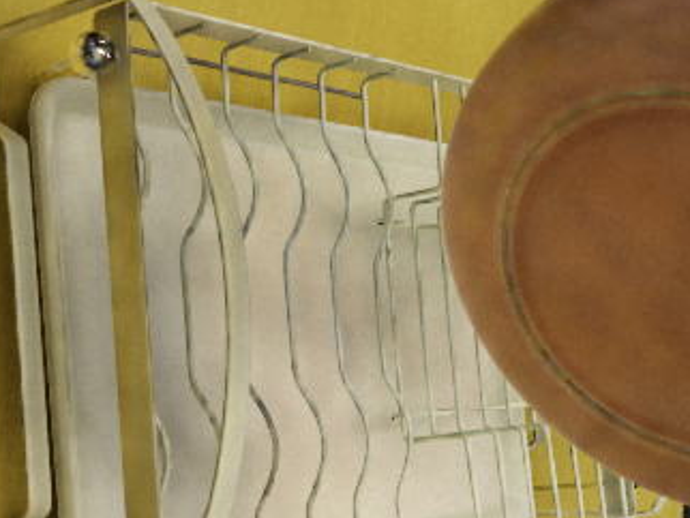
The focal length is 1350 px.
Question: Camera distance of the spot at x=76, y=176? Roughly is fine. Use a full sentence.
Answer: The camera's distance to the spot at x=76, y=176 comes out to 0.60 metres.

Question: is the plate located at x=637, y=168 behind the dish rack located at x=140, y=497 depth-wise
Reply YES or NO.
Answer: NO

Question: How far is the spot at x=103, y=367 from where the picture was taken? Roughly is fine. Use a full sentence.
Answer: The camera is separated from the spot at x=103, y=367 by 0.59 metres.

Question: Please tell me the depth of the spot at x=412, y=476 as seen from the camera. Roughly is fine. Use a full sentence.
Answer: The spot at x=412, y=476 is at a depth of 0.77 metres.

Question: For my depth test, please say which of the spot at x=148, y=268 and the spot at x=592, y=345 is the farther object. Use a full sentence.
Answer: Ranking the spot at x=148, y=268 and the spot at x=592, y=345 by depth, the farther comes out as the spot at x=148, y=268.

